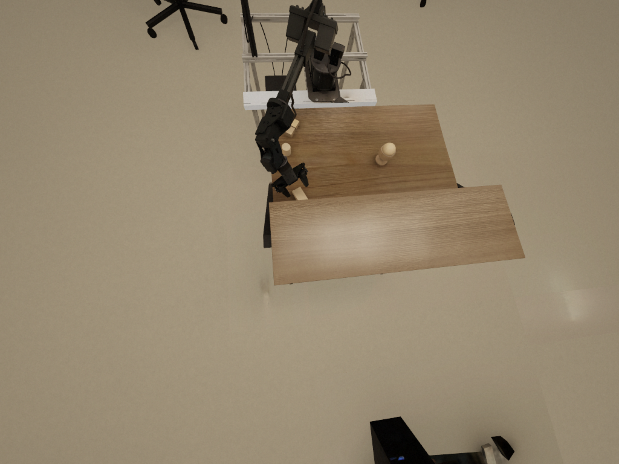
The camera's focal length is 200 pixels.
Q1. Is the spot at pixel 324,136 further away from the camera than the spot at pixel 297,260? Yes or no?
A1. Yes.

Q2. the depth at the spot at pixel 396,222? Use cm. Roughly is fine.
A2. 49 centimeters.

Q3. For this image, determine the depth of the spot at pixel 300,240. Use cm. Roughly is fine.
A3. 47 centimeters.

